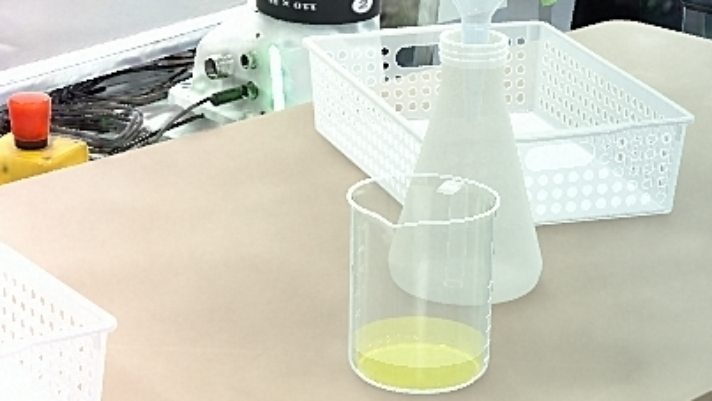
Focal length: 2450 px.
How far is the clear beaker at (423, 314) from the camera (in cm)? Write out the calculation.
Physical size ~ 14.1 cm
Edges: (423, 173), (423, 393)
Apparent size = 393 - 173 = 220 px
Distance = focal length * physical size / apparent size = 2450 * 14.1 / 220 = 157.0 cm
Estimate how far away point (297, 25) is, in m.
2.286
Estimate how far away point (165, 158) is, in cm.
187.1
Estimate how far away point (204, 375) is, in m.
1.481
